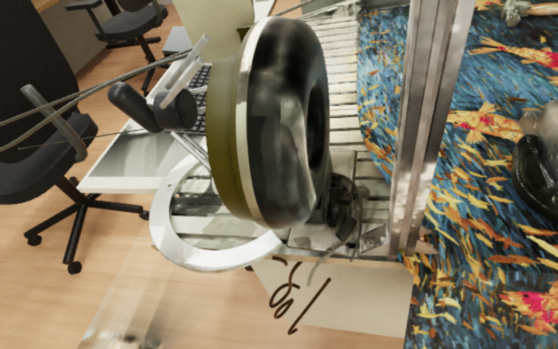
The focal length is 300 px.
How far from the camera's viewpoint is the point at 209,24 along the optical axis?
1.136 ft

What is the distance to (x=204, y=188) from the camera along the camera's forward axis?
534 millimetres

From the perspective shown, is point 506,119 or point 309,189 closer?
point 309,189

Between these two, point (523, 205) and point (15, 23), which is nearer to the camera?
point (523, 205)

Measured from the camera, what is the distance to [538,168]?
1.330 ft

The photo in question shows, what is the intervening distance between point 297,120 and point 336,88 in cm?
42.3

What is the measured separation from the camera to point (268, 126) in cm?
26.0

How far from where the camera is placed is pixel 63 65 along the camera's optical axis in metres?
1.141

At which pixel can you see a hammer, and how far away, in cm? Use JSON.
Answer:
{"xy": [522, 10], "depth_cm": 69.2}

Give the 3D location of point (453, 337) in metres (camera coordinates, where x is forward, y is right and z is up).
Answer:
(0.430, 0.249, -0.231)

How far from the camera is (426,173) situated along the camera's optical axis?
0.266m

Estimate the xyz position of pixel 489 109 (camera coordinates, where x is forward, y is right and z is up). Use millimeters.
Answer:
(524, 365, 113)

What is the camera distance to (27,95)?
0.983 m

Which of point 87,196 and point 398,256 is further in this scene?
point 87,196

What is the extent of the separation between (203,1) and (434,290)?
435 mm

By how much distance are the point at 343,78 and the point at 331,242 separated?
0.416 m

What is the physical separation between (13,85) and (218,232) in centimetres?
98.5

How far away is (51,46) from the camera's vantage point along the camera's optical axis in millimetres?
1087
